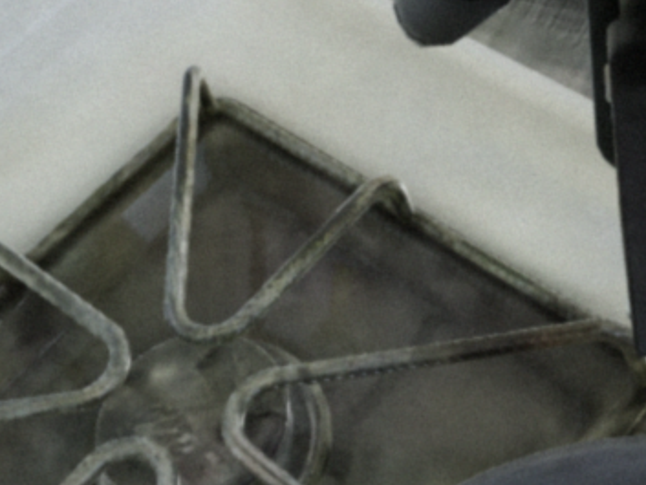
**Question:** How far away from the viewer does the burner grate at (86, 473) sit? Answer in cm.
**Answer:** 40.7 centimetres

**Question:** Of the two, pixel (90, 64) and pixel (493, 269), which is closest to the camera?
**Answer:** pixel (493, 269)

**Question:** Straight-line distance, the burner grate at (86, 473) to pixel (506, 130)? Answer in cm.
**Answer:** 19.4 centimetres

**Question:** I'd like the distance from the camera to pixel (165, 57). Answer in cm.
**Answer:** 55.8 centimetres

